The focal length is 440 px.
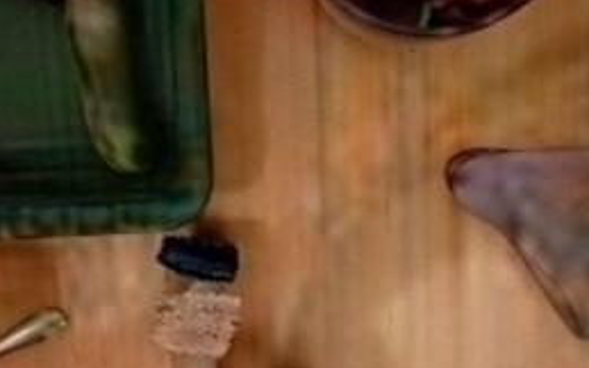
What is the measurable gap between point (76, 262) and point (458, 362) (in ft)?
0.881

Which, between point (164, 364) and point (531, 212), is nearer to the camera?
point (531, 212)

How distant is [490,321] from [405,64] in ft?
0.583

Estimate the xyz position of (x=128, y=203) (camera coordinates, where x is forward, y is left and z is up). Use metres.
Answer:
(0.225, 0.083, -0.011)

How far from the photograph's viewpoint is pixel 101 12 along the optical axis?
0.263 meters

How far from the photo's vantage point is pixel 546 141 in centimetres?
28.4

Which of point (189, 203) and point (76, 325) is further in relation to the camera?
point (76, 325)

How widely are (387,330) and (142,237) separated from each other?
0.177 m

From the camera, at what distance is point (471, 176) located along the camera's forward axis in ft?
0.913

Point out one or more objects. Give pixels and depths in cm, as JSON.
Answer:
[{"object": "green vegetable", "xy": [121, 110], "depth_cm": 26.3}]

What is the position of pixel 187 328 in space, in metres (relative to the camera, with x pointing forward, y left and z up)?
(0.268, 0.066, -0.090)

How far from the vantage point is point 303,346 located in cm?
29.1

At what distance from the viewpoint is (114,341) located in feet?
0.978

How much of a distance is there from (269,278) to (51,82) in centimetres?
18.8

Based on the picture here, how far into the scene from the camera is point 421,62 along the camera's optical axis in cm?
28.9

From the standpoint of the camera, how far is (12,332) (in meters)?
0.298

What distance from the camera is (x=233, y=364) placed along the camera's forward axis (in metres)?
0.293
